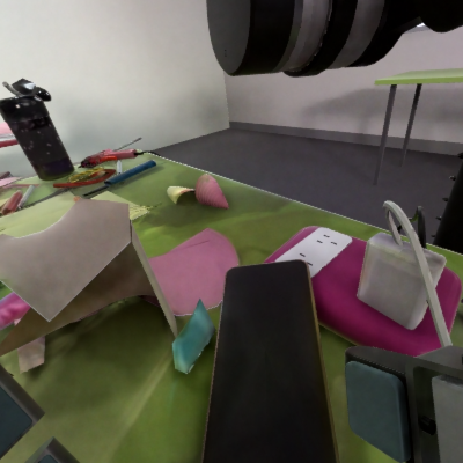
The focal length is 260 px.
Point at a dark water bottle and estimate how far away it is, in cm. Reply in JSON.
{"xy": [27, 118], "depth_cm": 54.2}
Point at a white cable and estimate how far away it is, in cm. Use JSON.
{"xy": [426, 277], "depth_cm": 11.6}
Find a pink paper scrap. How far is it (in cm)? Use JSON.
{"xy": [1, 183], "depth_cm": 60.8}
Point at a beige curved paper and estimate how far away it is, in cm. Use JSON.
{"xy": [65, 272], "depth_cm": 13.4}
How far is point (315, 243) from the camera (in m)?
0.253
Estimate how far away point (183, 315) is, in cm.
23.8
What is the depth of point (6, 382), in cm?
8.7
